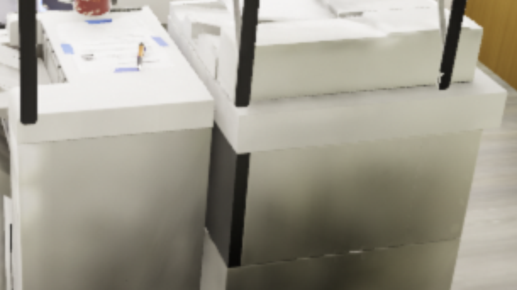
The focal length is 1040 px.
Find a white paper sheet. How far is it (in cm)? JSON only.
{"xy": [92, 46], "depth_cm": 232.0}
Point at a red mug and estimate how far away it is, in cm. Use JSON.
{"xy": [85, 4], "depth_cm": 240.2}
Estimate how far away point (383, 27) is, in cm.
211.7
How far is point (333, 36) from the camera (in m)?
2.079
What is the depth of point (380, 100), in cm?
210.4
